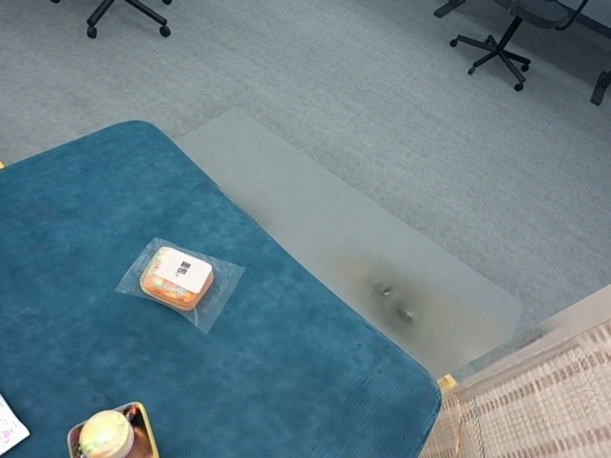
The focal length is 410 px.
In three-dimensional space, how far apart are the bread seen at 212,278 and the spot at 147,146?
approximately 31.6 cm
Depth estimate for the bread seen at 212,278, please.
approximately 55.0 cm
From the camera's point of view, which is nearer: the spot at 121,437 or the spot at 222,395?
the spot at 121,437
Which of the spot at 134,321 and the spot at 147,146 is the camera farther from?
the spot at 147,146
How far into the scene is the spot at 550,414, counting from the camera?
approximately 48.0 cm
